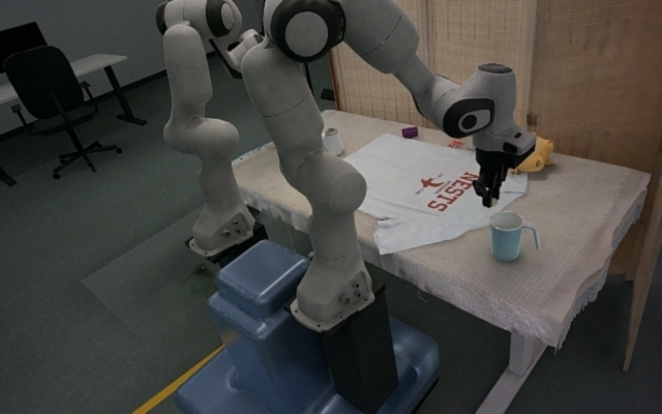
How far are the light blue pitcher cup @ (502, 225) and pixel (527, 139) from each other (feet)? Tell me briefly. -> Around 0.9 ft.
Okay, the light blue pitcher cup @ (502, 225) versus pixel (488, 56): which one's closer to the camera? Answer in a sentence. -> The light blue pitcher cup @ (502, 225) is nearer.
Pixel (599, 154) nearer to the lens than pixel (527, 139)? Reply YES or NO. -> NO
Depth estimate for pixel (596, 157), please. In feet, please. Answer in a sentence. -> It's roughly 5.3 ft from the lens.
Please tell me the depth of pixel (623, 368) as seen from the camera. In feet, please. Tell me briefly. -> Around 5.3 ft.
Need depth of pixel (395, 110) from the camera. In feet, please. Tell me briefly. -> 6.7 ft or so.
